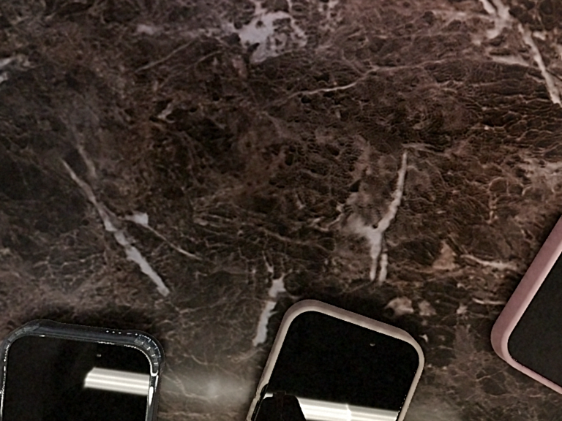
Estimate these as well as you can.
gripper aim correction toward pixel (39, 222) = 11.9 centimeters to the left, 0.8 centimeters up
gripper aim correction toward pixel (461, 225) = 10.0 centimeters to the right, 0.1 centimeters up
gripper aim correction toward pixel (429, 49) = 8.0 centimeters to the right, 8.7 centimeters up
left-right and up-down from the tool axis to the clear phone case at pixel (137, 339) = 6.8 centimeters to the left, 4.2 centimeters down
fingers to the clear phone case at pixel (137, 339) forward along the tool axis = 7.1 centimeters
